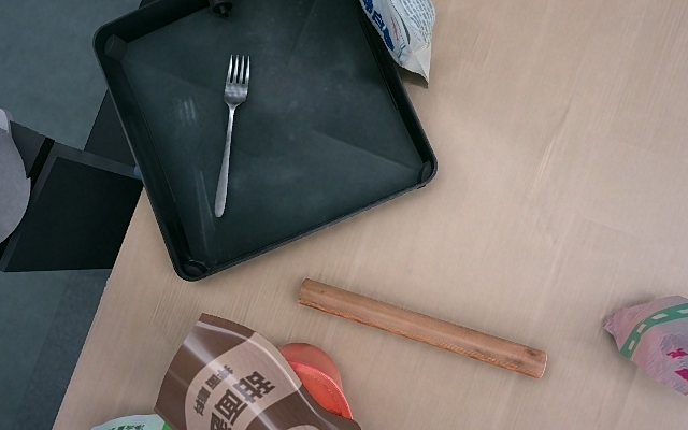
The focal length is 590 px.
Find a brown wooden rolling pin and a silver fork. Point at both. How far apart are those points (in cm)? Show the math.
Brown wooden rolling pin: pixel (512, 352), depth ≈ 54.9 cm
Silver fork: pixel (231, 94), depth ≈ 61.8 cm
Gap across the image ≈ 37.6 cm
Depth gap = 61.8 − 54.9 = 6.9 cm
Distance = √(gap across the image² + depth gap²) = √(37.6² + 6.9²) = 38.2 cm
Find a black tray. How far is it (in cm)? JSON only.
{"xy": [353, 134], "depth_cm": 60.4}
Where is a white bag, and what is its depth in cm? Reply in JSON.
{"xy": [399, 38], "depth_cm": 48.0}
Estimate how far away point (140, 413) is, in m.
0.613
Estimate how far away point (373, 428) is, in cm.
58.4
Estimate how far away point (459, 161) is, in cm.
59.4
